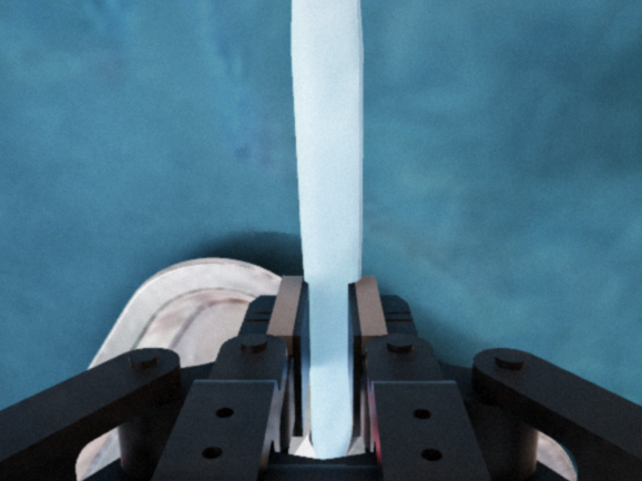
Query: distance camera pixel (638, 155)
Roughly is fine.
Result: Roughly 21 centimetres from the viewpoint.
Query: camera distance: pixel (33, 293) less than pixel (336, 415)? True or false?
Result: false
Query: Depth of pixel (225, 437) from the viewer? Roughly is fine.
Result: It's about 8 centimetres away.
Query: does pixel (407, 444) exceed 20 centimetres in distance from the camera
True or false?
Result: false
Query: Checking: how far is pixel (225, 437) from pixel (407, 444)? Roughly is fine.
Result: About 2 centimetres.
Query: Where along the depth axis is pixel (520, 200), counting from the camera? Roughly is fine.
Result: That's 22 centimetres.
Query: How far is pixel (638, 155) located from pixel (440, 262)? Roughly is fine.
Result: Somewhere around 7 centimetres.
